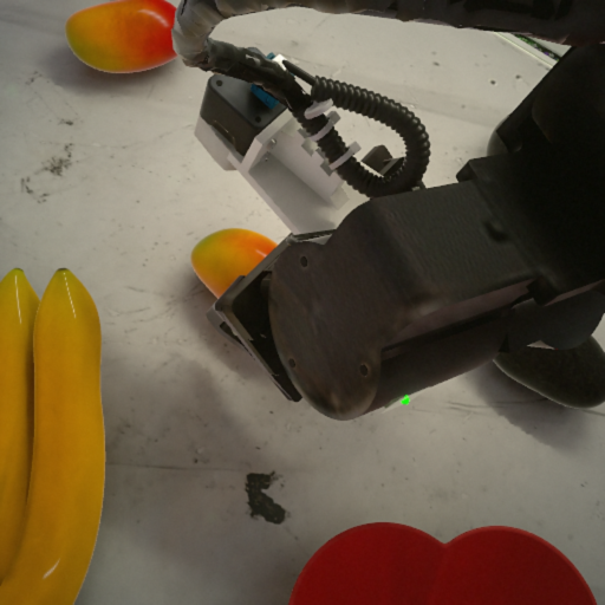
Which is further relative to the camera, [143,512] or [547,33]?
[143,512]

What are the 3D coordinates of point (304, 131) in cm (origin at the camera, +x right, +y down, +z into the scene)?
(0.1, -7.2, 28.6)

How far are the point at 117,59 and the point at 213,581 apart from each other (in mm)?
336

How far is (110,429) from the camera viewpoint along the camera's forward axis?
38.3cm

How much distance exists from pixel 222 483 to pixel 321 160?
0.195 metres

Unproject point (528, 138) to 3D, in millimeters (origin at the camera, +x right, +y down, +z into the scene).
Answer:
(76, -55, 229)

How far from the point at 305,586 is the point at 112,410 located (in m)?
0.146

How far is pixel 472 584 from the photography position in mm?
361

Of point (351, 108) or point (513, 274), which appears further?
point (351, 108)

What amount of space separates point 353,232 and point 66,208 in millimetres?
303

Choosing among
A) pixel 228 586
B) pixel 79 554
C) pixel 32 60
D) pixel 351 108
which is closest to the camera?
pixel 351 108

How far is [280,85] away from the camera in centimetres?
26.0

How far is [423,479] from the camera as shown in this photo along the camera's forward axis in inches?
15.95

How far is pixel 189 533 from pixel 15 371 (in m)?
0.126

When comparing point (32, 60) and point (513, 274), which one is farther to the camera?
point (32, 60)

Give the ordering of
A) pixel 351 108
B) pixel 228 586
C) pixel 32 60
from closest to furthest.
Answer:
1. pixel 351 108
2. pixel 228 586
3. pixel 32 60

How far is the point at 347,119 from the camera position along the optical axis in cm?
50.9

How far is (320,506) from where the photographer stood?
387 mm

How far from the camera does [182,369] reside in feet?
1.330

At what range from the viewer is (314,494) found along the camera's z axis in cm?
38.9

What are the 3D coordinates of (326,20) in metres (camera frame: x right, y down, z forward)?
(0.020, -0.227, 0.548)

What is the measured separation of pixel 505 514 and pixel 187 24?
1.118 feet

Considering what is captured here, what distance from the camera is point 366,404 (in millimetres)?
197
